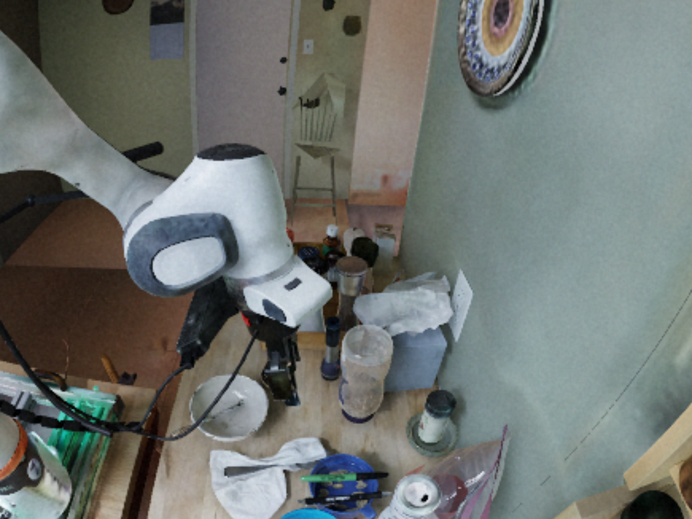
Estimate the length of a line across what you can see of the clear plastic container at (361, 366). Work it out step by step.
True size ~ 7.1 cm
Edge pixels: (342, 369), (386, 373)
Size in the image = sqrt((386 - 342)**2 + (373 - 369)**2) = 44 px
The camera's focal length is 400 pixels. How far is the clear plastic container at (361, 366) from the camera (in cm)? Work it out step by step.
Depth = focal length * true size / size in the image = 400 * 7.1 / 44 = 64.5 cm
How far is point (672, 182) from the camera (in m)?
0.25
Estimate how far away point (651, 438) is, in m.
0.25
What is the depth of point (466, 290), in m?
0.68
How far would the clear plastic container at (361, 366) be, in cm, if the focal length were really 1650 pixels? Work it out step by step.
Depth = focal length * true size / size in the image = 1650 * 7.1 / 44 = 266.2 cm
